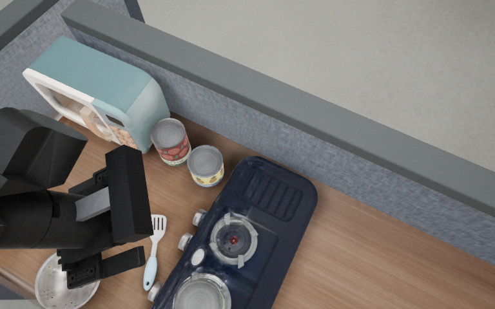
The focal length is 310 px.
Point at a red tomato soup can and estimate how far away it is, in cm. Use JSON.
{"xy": [167, 155], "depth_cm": 56.1}
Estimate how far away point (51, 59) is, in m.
0.519
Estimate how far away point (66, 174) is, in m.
0.281
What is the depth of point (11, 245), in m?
0.266
